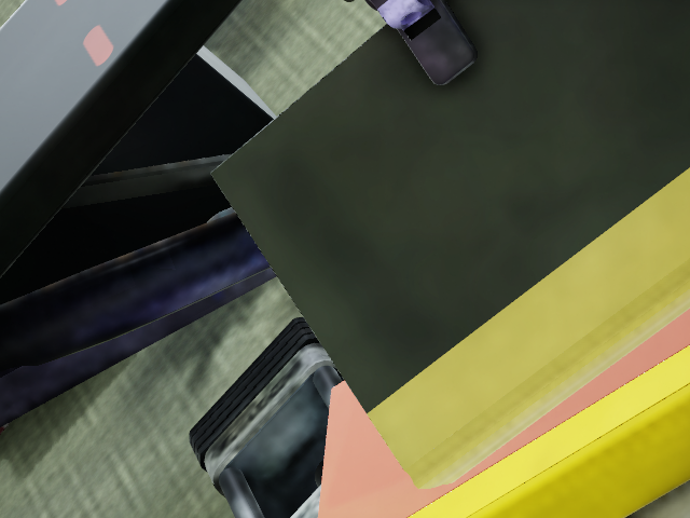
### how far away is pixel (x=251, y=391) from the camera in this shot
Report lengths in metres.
Pixel (x=251, y=391) sits about 2.21 m away.

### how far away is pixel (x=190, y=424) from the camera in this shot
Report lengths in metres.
Pixel (x=190, y=424) sits about 2.64 m away.

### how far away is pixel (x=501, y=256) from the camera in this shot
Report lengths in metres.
Pixel (x=501, y=256) sits about 1.12 m away.

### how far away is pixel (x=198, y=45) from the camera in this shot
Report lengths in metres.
Pixel (x=198, y=45) sits about 2.19 m away.

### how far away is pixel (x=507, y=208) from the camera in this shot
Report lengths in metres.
Pixel (x=507, y=208) sits about 1.12 m away.

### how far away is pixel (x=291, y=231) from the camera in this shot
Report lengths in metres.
Pixel (x=291, y=231) sits about 1.16 m away.

